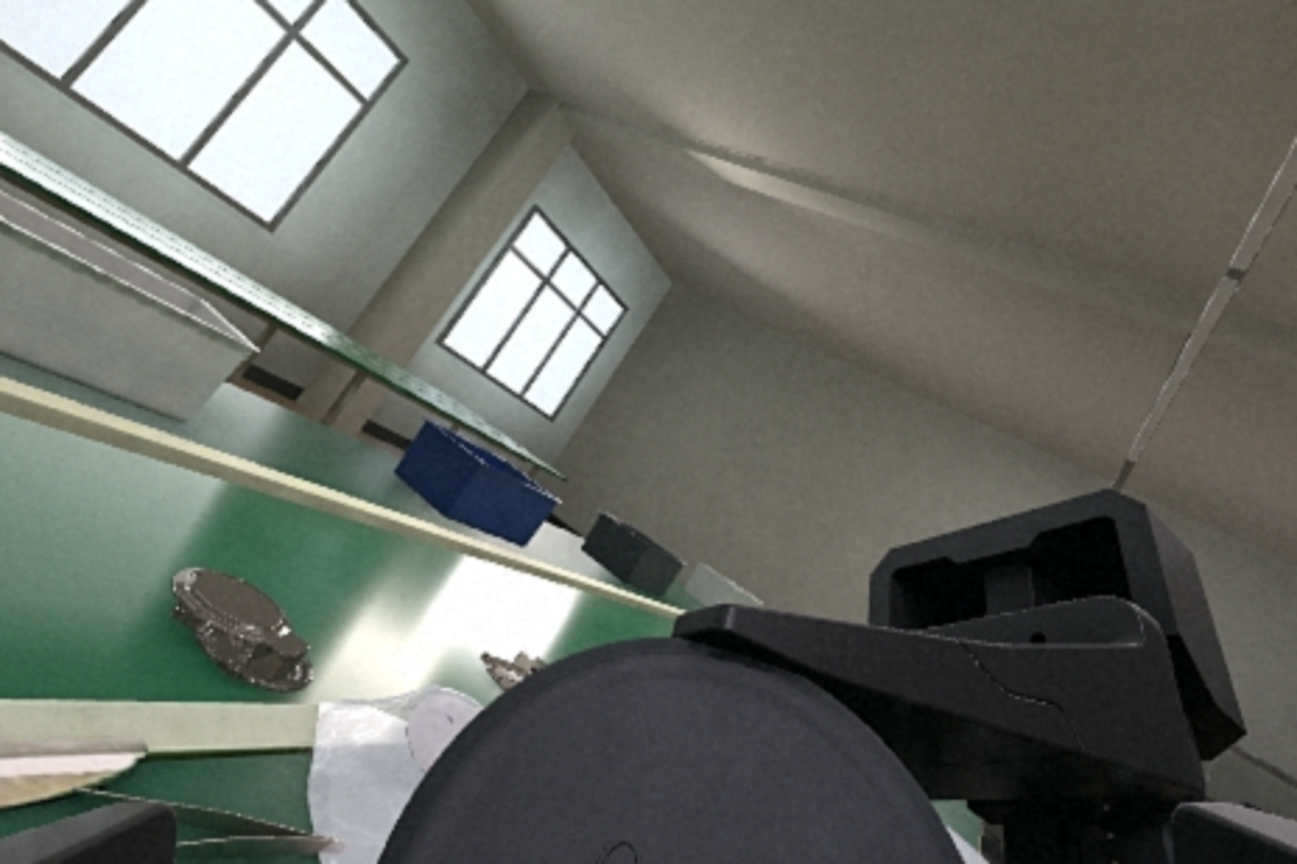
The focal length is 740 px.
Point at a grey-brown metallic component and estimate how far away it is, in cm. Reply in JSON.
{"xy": [211, 608], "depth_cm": 50.3}
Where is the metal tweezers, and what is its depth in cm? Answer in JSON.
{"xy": [278, 837], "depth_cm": 36.3}
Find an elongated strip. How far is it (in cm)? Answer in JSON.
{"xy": [62, 770], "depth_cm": 32.0}
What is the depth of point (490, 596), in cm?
109.1
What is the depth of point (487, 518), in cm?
142.3
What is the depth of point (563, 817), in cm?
7.9
